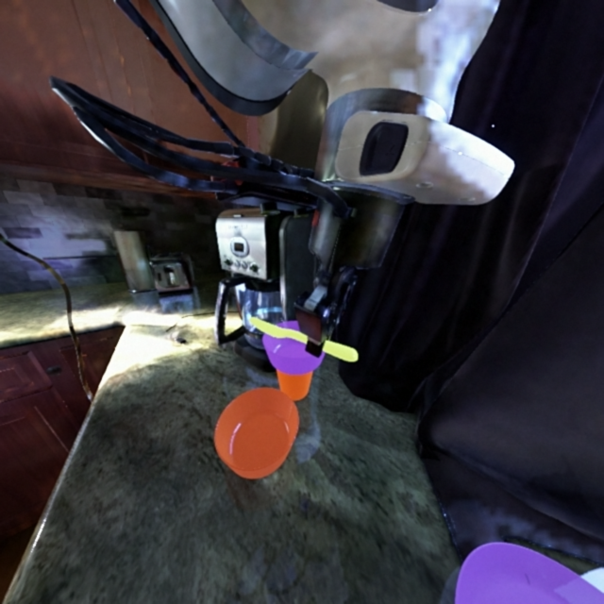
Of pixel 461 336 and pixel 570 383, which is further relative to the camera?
pixel 461 336

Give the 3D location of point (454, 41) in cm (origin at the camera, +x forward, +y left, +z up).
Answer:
(9.5, -8.1, 13.8)

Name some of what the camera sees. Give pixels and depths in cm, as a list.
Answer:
- toaster (172, 279): 85.0 cm
- yellow knife (258, 325): 27.4 cm
- tan rectangular block (130, 262): 84.8 cm
- orange bowl (263, 433): 29.2 cm

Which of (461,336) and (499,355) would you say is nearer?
(499,355)

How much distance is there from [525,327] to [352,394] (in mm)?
276

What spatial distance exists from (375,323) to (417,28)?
422 mm

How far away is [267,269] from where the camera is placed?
1.088ft

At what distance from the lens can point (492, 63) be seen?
0.211m

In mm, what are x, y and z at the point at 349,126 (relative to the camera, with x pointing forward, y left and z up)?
(110, -29, 108)

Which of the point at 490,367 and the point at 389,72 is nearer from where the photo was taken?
the point at 389,72

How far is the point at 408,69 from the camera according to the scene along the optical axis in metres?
0.096

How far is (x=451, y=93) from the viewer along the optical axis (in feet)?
0.349

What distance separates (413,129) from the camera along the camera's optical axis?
0.251ft

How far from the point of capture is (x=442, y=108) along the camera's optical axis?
10.6 cm

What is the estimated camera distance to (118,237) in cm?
80.3

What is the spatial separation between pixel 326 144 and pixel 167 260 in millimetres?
954

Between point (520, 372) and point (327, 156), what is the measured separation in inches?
12.08

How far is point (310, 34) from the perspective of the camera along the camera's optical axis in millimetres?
84
